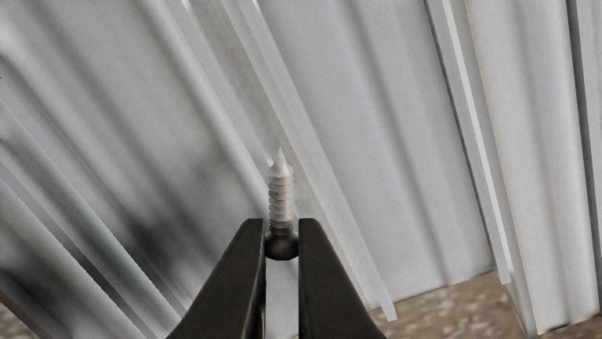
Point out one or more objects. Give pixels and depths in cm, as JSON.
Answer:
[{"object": "screw", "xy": [287, 243], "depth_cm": 10.8}]

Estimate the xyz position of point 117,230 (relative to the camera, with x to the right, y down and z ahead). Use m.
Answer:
(-0.032, 0.010, 0.112)

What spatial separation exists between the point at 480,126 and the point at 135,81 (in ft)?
0.18

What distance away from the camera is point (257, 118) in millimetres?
106

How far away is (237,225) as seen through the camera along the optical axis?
0.12 metres

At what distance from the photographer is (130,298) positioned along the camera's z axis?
12.6 centimetres

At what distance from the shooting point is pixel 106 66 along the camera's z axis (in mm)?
97

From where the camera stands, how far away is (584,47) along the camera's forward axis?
3.95 inches

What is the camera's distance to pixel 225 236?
0.12 m

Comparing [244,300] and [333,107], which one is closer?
[244,300]

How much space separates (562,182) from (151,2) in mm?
82

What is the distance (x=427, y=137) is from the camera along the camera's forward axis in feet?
0.37

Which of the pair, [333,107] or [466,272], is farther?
[466,272]

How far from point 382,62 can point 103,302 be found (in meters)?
0.07

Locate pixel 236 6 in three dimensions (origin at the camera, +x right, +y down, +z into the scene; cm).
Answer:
(-0.9, -2.3, 9.4)

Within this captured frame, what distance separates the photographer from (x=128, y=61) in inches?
3.82

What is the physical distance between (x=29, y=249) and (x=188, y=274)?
2.9 centimetres

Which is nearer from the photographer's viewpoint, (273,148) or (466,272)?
(273,148)
